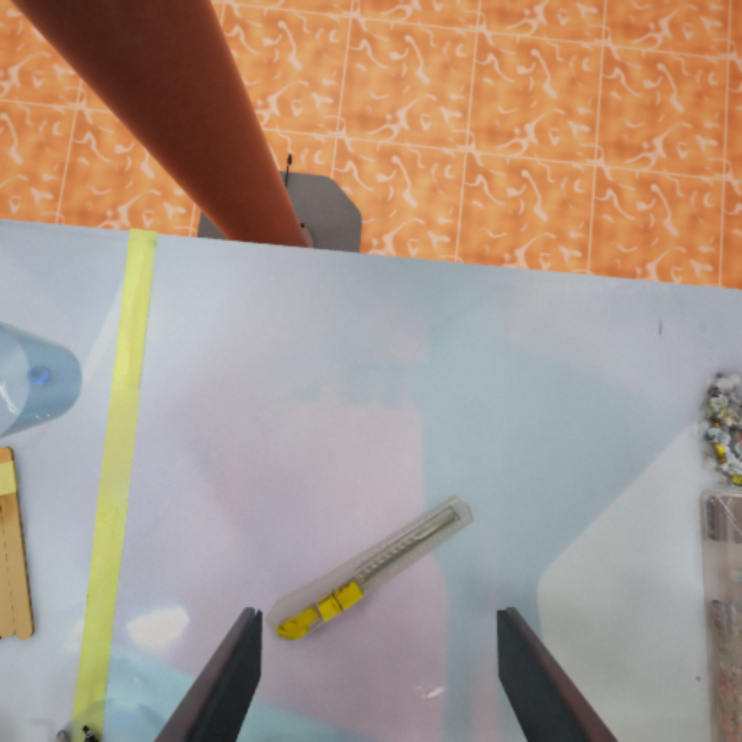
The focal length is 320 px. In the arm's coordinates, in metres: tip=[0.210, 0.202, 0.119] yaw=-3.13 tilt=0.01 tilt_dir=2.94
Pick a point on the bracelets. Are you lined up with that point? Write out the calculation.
Bracelets: at (722, 452)
Where the gripper would land: (374, 529)
Gap right in the picture ≈ 0.209 m
Gap up in the picture ≈ 0.049 m
Picture right, in the arm's axes = (cos(yaw), sin(yaw)) = (cos(-3.13), sin(-3.13)) = (-1.000, -0.012)
Picture up, in the arm's axes = (-sin(yaw), cos(yaw)) = (0.012, -1.000)
Move = gap right × picture right + gap up × picture up = 0.209 × (-1.000, -0.012) + 0.049 × (0.012, -1.000) = (-0.208, -0.052) m
Target = tip + move = (0.210, 0.202) + (-0.208, -0.052) = (0.002, 0.150) m
Length of the move = √((-0.208)² + (-0.052)²) = 0.214 m
Lined up (within 0.02 m)? 0.214 ≥ 0.02, so no
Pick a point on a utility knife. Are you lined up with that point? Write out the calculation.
Utility knife: at (339, 593)
Where the gripper would land: (374, 529)
Gap right in the picture ≈ -0.019 m
Gap up in the picture ≈ -0.032 m
Picture right, in the arm's axes = (cos(yaw), sin(yaw)) = (cos(-3.13), sin(-3.13)) = (-1.000, -0.012)
Picture up, in the arm's axes = (-sin(yaw), cos(yaw)) = (0.012, -1.000)
Move = gap right × picture right + gap up × picture up = -0.019 × (-1.000, -0.012) + (-0.032) × (0.012, -1.000) = (0.019, 0.032) m
Target = tip + move = (0.210, 0.202) + (0.019, 0.032) = (0.229, 0.234) m
Length of the move = √(0.019² + 0.032²) = 0.037 m
Lined up (within 0.02 m)? 0.037 ≥ 0.02, so no
